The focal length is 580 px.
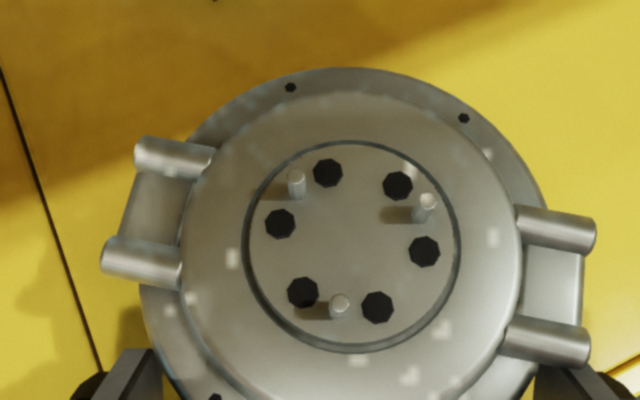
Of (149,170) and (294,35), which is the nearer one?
(149,170)

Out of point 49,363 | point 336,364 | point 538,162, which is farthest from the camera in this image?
point 538,162

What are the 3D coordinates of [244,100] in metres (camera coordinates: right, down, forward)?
(-0.018, -0.024, 0.139)

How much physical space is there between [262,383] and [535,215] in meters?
0.067

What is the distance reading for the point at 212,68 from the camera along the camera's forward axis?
220mm

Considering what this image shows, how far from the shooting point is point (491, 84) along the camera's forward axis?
22.0 centimetres

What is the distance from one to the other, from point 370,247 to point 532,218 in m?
0.036

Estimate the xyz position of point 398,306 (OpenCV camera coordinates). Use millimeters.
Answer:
(16, 21, 114)

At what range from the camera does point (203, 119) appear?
213 mm

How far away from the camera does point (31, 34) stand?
0.734 feet

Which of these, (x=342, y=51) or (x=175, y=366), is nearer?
(x=175, y=366)

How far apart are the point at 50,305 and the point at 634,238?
0.199 meters

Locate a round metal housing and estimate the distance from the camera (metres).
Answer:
[305, 251], 0.118 metres

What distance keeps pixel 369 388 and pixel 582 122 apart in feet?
0.496

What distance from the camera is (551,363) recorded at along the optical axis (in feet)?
0.383

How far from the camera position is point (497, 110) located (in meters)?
0.216

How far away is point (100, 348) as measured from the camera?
18.5 centimetres

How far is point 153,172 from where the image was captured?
129mm
